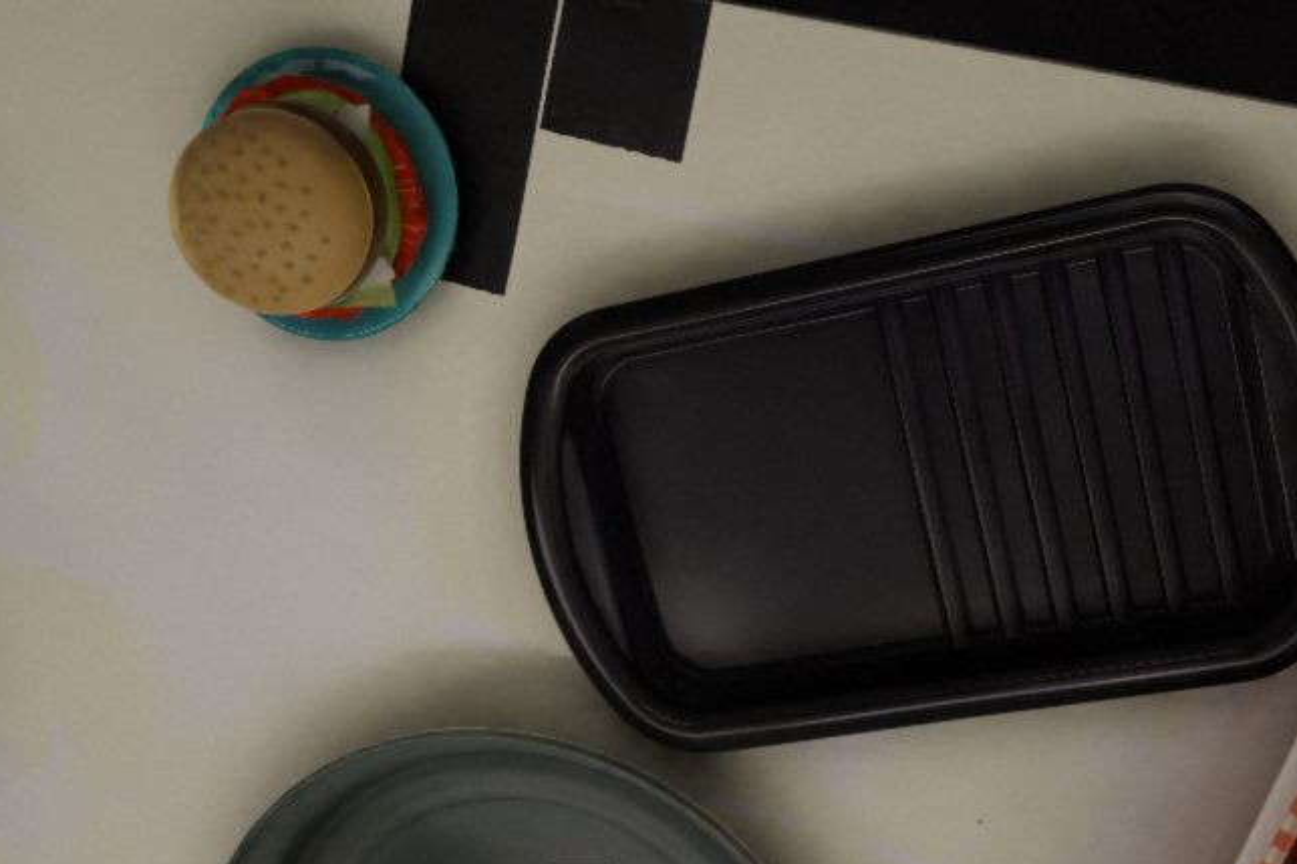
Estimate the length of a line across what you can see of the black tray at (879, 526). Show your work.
True size ≈ 15.3 cm
Opposite edges: (891, 243), (995, 714)
Size in the image = √((995 − 891)² + (714 − 243)²) = 482 px
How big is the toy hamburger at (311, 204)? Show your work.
True size ≈ 8.2 cm
Opposite edges: (180, 155), (420, 245)
Size in the image = √((420 − 180)² + (245 − 155)²) = 256 px
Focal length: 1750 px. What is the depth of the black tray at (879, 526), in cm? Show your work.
Distance from the camera = focal length × true size ÷ size in the image = 1750 × 15.3 ÷ 482 = 55.5 cm
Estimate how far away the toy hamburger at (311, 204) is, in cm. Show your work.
Distance from the camera = focal length × true size ÷ size in the image = 1750 × 8.2 ÷ 256 = 56.1 cm
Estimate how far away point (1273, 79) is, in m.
1.23
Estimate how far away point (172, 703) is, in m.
0.68
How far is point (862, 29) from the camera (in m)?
0.54
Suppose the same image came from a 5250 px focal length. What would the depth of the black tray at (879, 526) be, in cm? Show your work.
Distance from the camera = focal length × true size ÷ size in the image = 5250 × 15.3 ÷ 482 = 166.6 cm
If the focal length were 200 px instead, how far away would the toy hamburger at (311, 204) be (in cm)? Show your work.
Distance from the camera = focal length × true size ÷ size in the image = 200 × 8.2 ÷ 256 = 6.4 cm
